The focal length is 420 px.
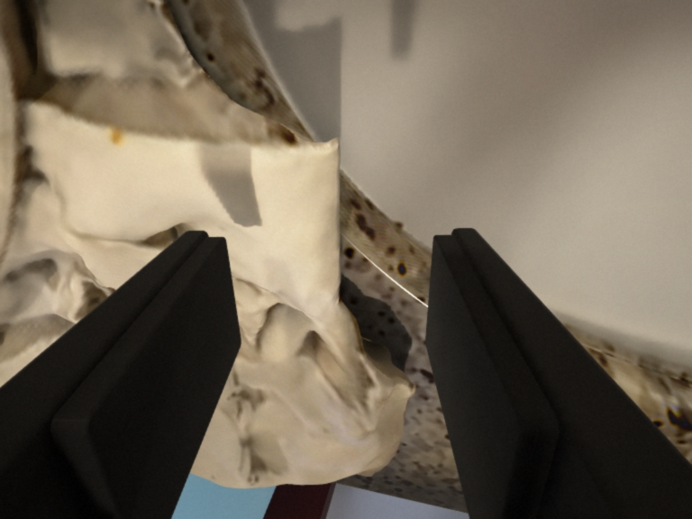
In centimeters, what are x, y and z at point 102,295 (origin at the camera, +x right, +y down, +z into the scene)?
(-8.8, 1.3, 15.1)

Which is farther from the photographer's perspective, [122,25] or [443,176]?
[443,176]

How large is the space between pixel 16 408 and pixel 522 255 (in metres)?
0.163

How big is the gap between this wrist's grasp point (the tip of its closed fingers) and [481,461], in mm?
39

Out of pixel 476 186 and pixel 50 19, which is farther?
pixel 476 186

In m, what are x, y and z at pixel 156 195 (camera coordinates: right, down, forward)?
(-0.046, -0.016, 0.101)

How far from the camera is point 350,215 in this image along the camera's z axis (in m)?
0.133

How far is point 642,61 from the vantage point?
0.192m

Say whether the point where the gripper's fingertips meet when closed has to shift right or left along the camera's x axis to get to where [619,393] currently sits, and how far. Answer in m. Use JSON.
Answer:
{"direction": "right", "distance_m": 0.025}

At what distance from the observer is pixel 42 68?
0.117 m

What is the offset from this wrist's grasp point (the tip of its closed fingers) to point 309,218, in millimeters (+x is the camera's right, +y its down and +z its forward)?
(-6, -16, 27)

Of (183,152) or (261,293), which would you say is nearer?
(183,152)

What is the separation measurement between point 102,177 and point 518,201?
0.150m

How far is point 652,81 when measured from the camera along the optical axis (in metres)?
0.192

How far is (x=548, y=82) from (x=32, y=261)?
8.81 inches

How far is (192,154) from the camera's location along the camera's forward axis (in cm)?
9.0

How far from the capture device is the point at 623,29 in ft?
0.622

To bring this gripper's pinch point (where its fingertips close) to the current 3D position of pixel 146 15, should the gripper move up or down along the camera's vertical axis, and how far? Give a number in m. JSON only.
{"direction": "up", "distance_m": 0.064}

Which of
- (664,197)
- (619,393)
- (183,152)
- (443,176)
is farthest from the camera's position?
(664,197)

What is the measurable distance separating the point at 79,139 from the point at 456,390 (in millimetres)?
105

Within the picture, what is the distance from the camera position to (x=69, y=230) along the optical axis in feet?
0.383

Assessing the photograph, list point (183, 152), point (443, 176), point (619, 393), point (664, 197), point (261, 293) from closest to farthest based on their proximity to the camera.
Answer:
point (619, 393)
point (183, 152)
point (261, 293)
point (443, 176)
point (664, 197)

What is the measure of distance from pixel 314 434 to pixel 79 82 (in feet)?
0.401

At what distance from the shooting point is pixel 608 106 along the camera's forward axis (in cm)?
19.1

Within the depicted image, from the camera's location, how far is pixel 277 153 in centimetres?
9.1

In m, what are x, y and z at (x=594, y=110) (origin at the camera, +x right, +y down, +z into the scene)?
(0.113, -0.068, 0.190)

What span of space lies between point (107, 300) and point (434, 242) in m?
0.047
